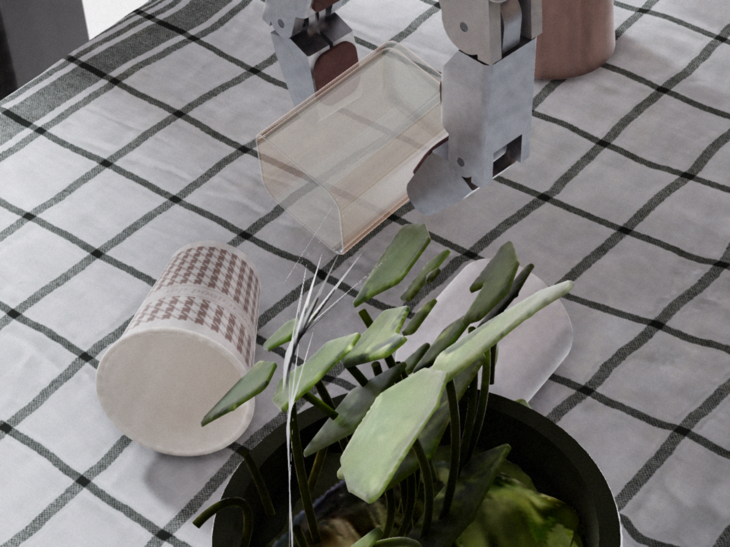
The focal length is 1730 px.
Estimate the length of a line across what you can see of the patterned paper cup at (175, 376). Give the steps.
Physical size ~ 10.7 cm
Edges: (171, 455), (183, 246)
Size in the image = sqrt((183 - 171)**2 + (455 - 246)**2) = 209 px
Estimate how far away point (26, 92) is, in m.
1.06
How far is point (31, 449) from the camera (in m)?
0.84
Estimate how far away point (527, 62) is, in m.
0.82
